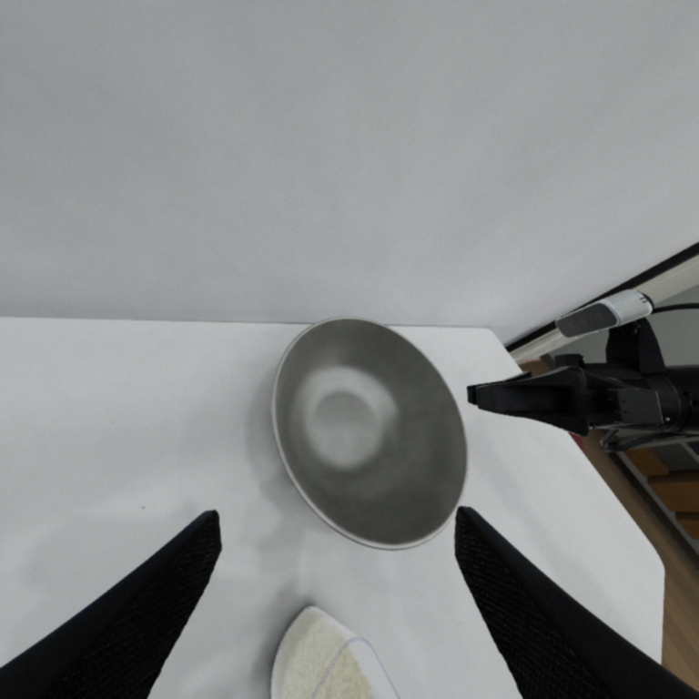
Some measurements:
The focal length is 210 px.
Tell me the end-effector-frame translation to the clear container at (x=312, y=663). In centimeters, please. Use a full sentence. Move the gripper 1.7 centimeters to the left, 10.9 centimeters down and 1.9 centimeters forward.
wrist camera vertical offset from the gripper's centerline to the silver metal container at (x=351, y=381)
In centimeters, please. Tell me briefly. About 0.4 centimeters up.
how much do i slide the jaws over and up or down so they're lined up on the spot at (x=339, y=692)
In centimeters, please. Reply in plain English. 0.2 centimeters to the left and 14.9 centimeters down, then it's aligned.
Is the spot at (x=278, y=544) positioned to the left or right of the gripper in this frame? Tell me briefly. Left, no doubt.
Would the hand remain short of the silver metal container at (x=351, y=381) following a 10 centimeters forward move along its axis? yes
